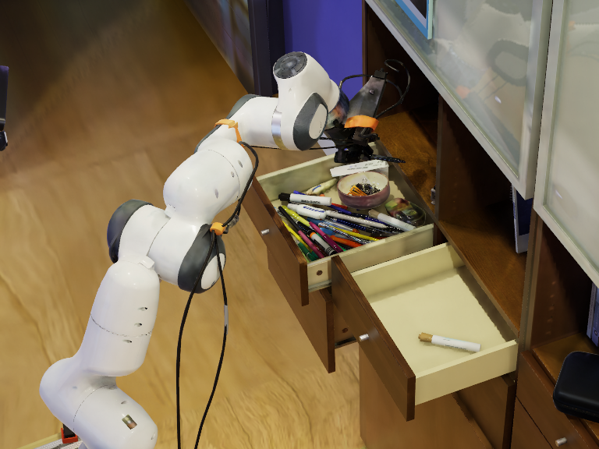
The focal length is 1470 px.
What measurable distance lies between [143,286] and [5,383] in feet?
5.859

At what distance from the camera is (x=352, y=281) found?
2844mm

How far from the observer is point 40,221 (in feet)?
15.117

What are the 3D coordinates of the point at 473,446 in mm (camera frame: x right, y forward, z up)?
(360, 3036, -458)

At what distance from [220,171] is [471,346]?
647mm

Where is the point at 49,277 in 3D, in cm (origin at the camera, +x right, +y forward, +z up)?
(-75.2, 442.4, -15.8)

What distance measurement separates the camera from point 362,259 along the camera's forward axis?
117.13 inches

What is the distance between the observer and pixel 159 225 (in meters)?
2.505

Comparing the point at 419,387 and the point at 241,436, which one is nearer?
the point at 419,387

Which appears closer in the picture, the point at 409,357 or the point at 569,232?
the point at 569,232

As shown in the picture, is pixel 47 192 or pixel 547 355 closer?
pixel 547 355

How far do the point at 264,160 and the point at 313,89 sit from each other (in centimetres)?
203.6

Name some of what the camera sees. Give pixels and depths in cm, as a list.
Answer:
- white marker (402, 226): 306.2 cm

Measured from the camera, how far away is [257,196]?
3.040m

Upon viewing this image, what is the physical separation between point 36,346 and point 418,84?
1.598 m

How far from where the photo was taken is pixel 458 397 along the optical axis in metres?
3.070

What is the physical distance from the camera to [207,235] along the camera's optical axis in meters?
2.492

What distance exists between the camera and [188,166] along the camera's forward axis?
2523 mm
